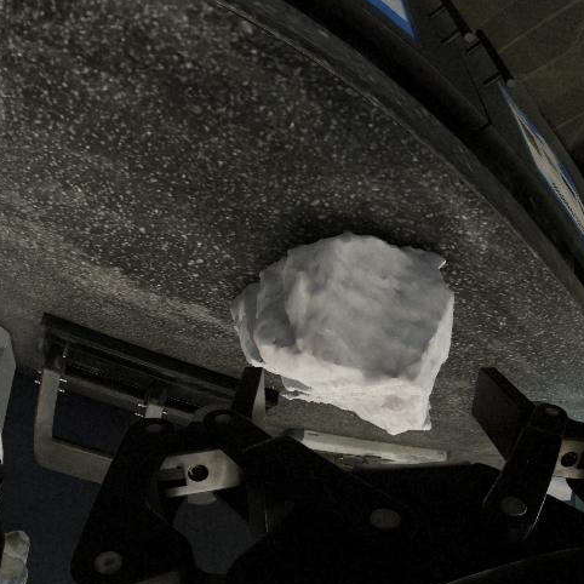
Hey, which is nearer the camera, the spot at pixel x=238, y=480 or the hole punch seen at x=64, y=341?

spot at pixel x=238, y=480

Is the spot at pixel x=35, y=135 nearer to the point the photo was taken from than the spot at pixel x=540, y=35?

yes

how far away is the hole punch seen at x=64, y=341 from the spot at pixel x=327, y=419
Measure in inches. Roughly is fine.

13

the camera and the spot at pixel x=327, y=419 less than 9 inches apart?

no

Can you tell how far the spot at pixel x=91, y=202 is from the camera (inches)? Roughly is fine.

8

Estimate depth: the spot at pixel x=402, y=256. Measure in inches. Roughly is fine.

8

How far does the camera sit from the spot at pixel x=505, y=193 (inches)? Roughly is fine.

8

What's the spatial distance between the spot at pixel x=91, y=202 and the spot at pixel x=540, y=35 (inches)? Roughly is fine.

42

